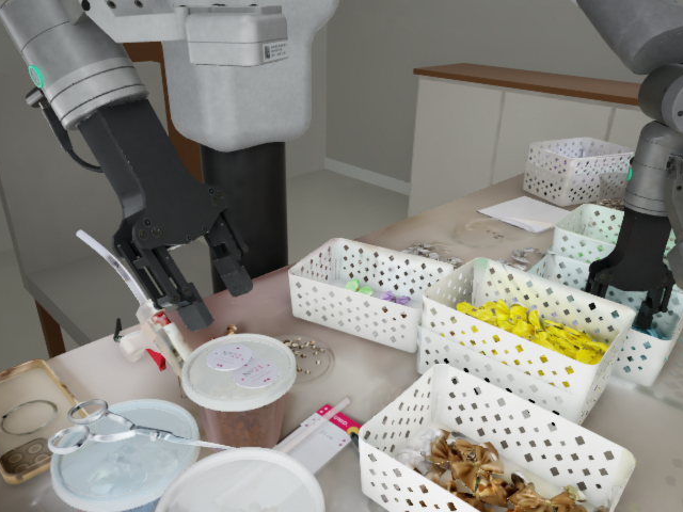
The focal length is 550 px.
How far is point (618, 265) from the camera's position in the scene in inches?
23.83

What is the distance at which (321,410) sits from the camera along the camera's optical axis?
0.552 meters

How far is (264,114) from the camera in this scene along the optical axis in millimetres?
750

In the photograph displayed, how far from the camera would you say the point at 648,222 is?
0.583 m

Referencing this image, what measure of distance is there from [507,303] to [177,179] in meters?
0.427

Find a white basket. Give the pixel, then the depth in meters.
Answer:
(387,469), 0.422 meters

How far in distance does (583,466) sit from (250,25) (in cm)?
42.1

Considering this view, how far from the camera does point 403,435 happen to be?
50.2cm

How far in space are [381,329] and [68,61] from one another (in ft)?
1.430

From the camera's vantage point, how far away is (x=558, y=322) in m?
0.608

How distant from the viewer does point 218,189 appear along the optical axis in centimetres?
39.4

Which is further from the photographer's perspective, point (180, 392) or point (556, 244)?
point (556, 244)

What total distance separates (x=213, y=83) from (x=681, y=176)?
538mm

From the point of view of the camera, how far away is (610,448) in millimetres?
433

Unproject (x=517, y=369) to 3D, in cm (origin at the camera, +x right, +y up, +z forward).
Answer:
(16.6, -10.7, 51.4)

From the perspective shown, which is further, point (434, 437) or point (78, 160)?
point (434, 437)

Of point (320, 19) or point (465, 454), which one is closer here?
point (465, 454)

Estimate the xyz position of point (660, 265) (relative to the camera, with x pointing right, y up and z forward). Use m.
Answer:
(0.354, -0.010, 0.604)
